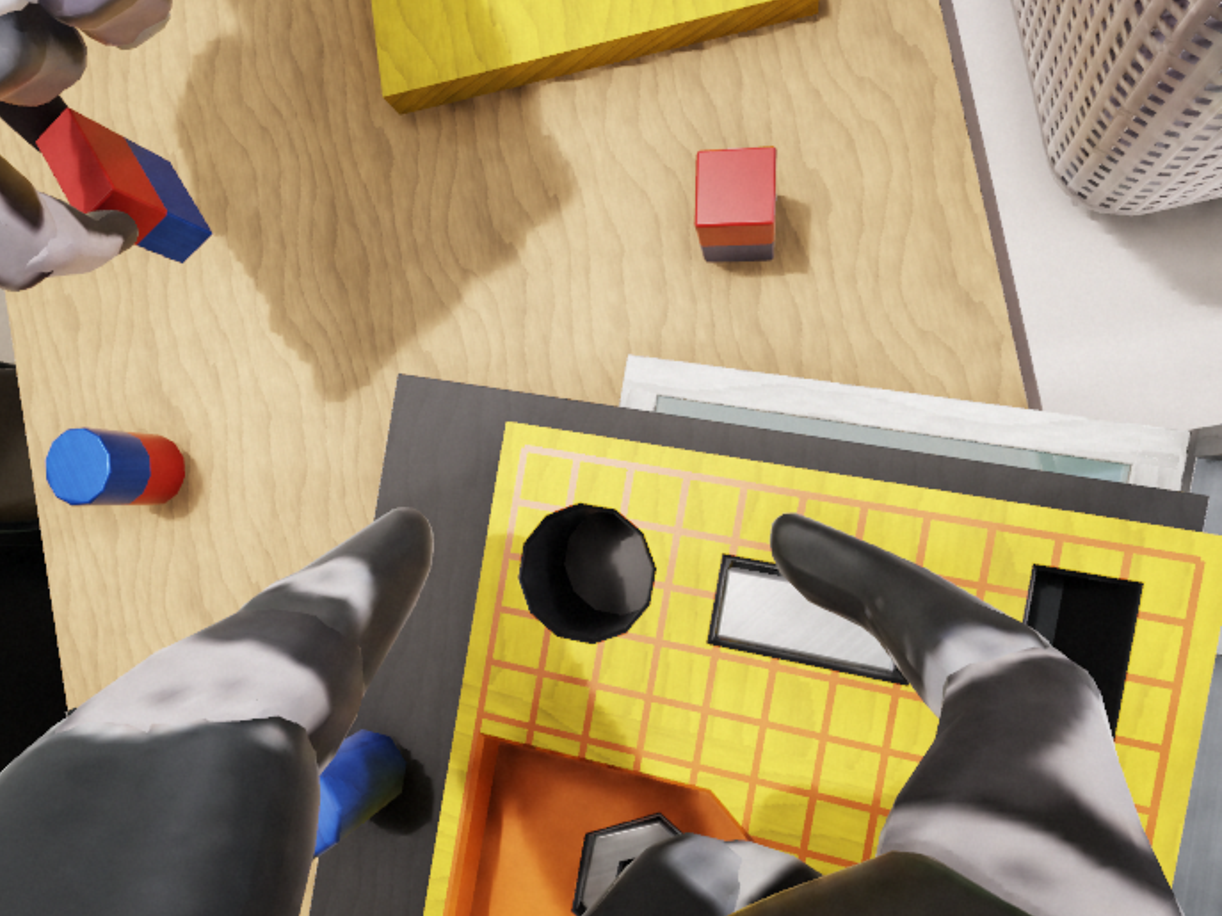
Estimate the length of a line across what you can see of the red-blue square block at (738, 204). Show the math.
Real size ≈ 1.7 cm
Opposite edges: (695, 203), (775, 205)
Size in the image = √((775 − 695)² + (205 − 203)²) = 80 px
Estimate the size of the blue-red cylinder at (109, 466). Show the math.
Real size ≈ 3.6 cm
Opposite edges: (46, 466), (184, 466)
Size in the image = 184 − 46 = 138 px
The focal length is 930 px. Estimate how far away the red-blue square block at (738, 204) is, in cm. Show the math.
Distance = focal length × real size ÷ size in the image = 930 × 1.7 ÷ 80 = 19.8 cm
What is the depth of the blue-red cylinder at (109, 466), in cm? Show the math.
Distance = focal length × real size ÷ size in the image = 930 × 3.6 ÷ 138 = 24.3 cm
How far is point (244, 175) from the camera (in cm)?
26.4
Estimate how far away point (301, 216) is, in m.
0.259
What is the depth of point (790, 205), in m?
0.227
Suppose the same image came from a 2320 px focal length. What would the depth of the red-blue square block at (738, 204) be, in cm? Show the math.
Distance = focal length × real size ÷ size in the image = 2320 × 1.7 ÷ 80 = 49.3 cm
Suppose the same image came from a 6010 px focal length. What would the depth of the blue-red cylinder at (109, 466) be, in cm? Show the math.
Distance = focal length × real size ÷ size in the image = 6010 × 3.6 ÷ 138 = 156.8 cm
